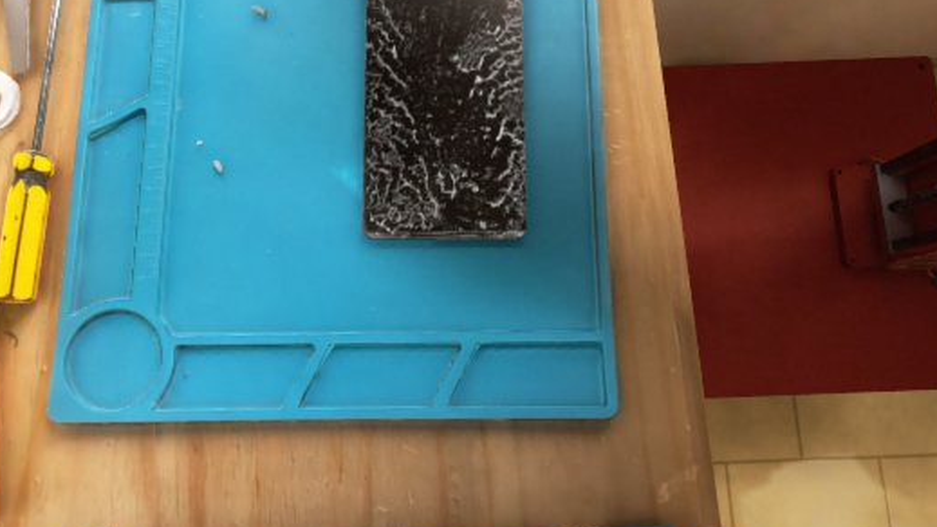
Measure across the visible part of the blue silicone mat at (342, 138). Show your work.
Actual size ≈ 24.2 cm
Endpoints: (75, 141), (602, 136)
Apparent size = √((602 - 75)² + (141 - 136)²) = 527 px
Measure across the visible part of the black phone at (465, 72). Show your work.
Actual size ≈ 7.3 cm
Endpoints: (364, 74), (523, 72)
Apparent size = √((523 - 364)² + (74 - 72)²) = 159 px
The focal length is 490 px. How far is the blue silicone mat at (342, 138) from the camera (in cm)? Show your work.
Depth = focal length × actual size / apparent size = 490 × 24.2 / 527 = 22.5 cm
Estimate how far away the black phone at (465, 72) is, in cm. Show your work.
Depth = focal length × actual size / apparent size = 490 × 7.3 / 159 = 22.5 cm
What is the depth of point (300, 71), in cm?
23.0
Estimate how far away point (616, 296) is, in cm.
21.8
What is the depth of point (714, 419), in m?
1.02
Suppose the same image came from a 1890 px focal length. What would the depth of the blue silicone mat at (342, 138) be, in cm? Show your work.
Depth = focal length × actual size / apparent size = 1890 × 24.2 / 527 = 86.8 cm
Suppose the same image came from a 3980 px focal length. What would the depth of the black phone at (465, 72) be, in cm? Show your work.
Depth = focal length × actual size / apparent size = 3980 × 7.3 / 159 = 182.7 cm
